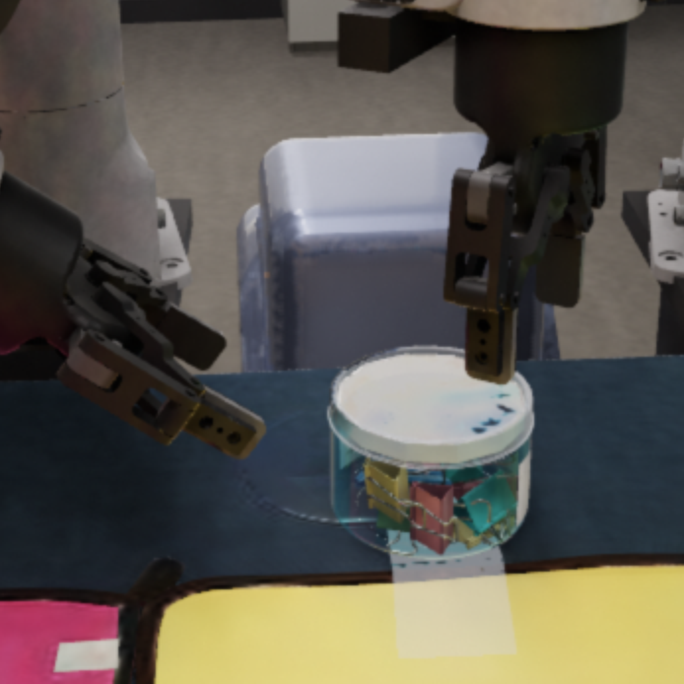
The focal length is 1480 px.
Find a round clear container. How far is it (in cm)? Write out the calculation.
Pixel: (371, 505)
Opposite edges: (331, 490), (527, 500)
Apparent span = sqrt((527 - 331)**2 + (500 - 490)**2) = 196 px
True span ~ 9.8 cm
Distance = focal length * true span / apparent span = 1480 * 9.8 / 196 = 74.0 cm
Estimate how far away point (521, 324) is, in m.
1.09
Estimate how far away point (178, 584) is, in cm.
71.3
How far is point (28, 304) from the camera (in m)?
0.65
